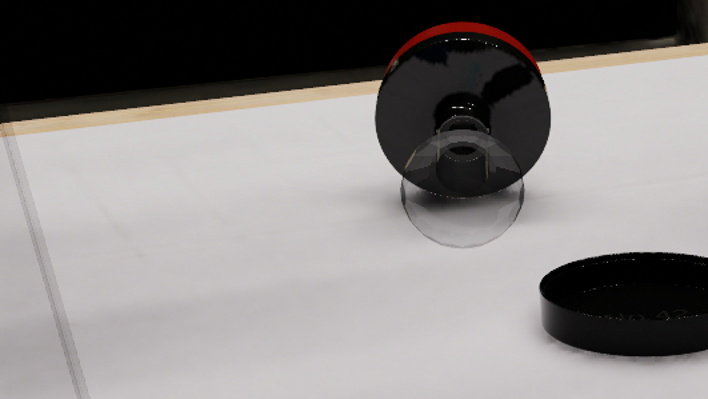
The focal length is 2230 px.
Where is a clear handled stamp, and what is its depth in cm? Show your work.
Location: (436, 92)
Opposite edges: (376, 100), (535, 163)
Size in pixels = √((535 - 376)² + (163 - 100)²) = 171 px
Actual size ≈ 5.1 cm
Depth = focal length · actual size / size in pixels = 2230 · 5.1 / 171 = 66.5 cm
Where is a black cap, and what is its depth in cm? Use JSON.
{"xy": [706, 304], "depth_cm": 56.6}
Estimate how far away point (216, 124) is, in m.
0.768
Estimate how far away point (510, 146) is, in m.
0.659
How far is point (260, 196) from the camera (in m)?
0.682
